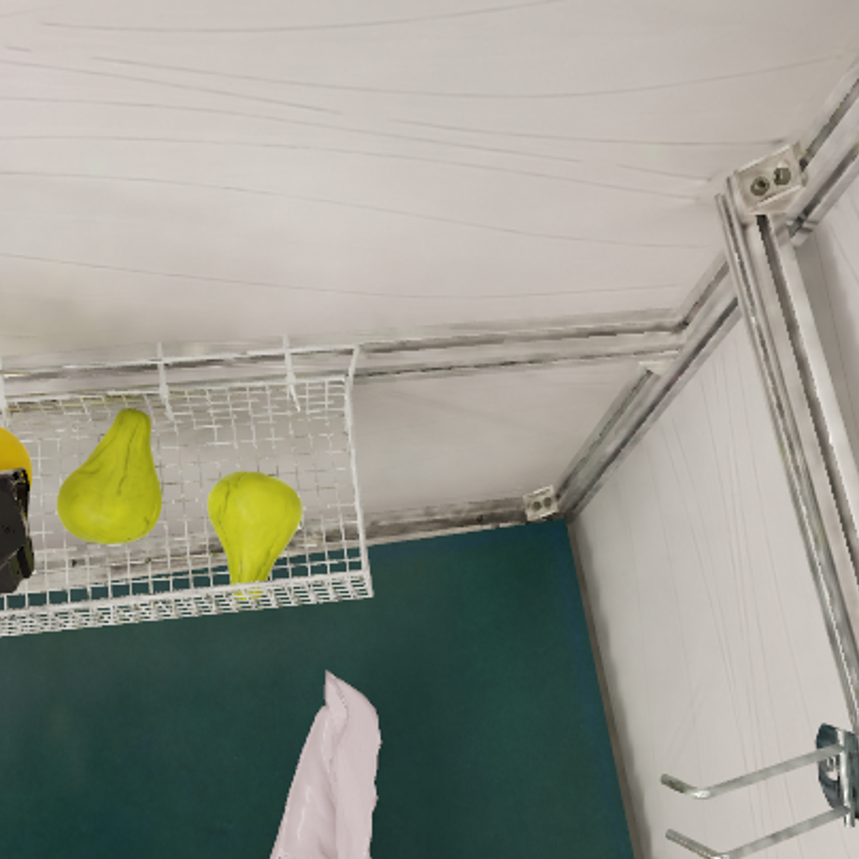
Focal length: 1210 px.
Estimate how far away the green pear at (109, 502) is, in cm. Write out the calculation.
True size ≈ 7.6 cm
Edge pixels: (80, 539), (150, 451)
Size in the image = √((150 − 80)² + (539 − 451)²) = 112 px
Depth = focal length × true size / size in the image = 1210 × 7.6 / 112 = 82.1 cm
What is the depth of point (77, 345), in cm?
81.6
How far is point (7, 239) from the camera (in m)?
0.680
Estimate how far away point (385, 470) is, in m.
1.168
